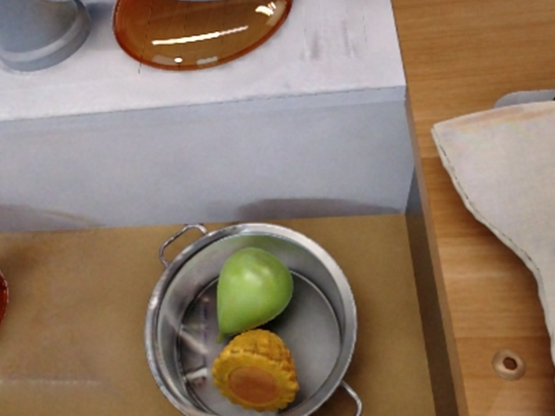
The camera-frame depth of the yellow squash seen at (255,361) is 0.219 meters.
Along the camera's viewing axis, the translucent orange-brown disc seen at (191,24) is 0.212 meters out.
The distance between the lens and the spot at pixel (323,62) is 0.210 meters.
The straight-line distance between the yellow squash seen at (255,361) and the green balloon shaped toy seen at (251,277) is 0.037 meters.
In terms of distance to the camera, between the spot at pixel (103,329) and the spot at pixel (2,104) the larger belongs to the spot at pixel (103,329).
